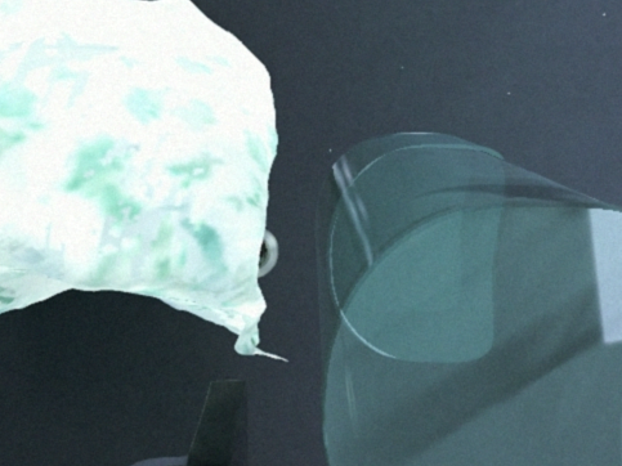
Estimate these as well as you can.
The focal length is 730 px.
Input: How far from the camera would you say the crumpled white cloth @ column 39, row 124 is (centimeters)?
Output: 18.1 centimeters
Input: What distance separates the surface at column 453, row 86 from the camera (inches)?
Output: 14.2 inches
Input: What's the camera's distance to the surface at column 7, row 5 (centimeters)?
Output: 20.0 centimeters
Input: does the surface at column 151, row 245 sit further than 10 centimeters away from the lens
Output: yes
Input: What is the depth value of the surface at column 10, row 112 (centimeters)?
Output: 18.1 centimeters
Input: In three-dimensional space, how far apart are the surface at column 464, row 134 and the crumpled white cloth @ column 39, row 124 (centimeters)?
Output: 23.5 centimeters
